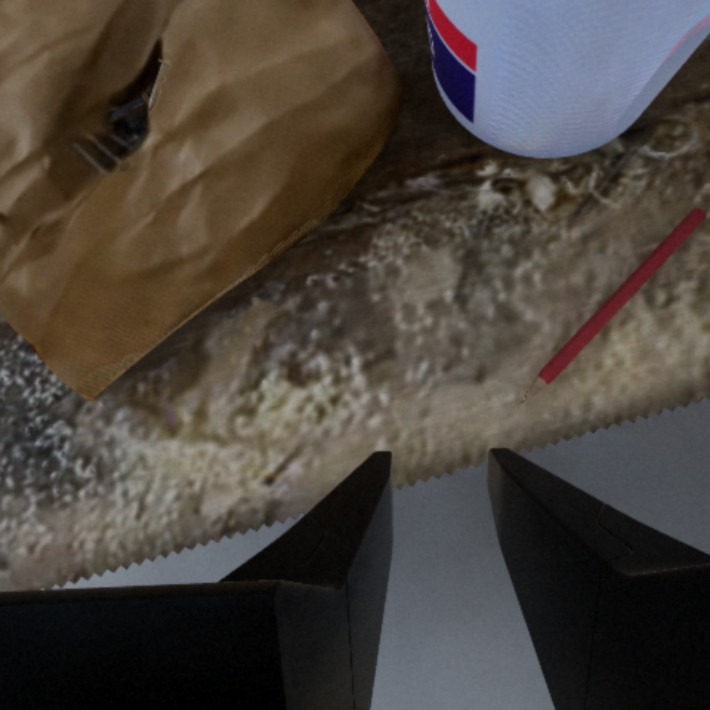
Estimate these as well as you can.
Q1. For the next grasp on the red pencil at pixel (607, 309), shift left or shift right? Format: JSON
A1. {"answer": "right"}

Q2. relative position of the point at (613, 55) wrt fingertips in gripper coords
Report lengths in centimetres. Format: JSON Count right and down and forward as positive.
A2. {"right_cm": 5.3, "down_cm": -10.2, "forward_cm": 5.1}

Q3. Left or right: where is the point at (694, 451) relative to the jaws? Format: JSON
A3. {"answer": "right"}

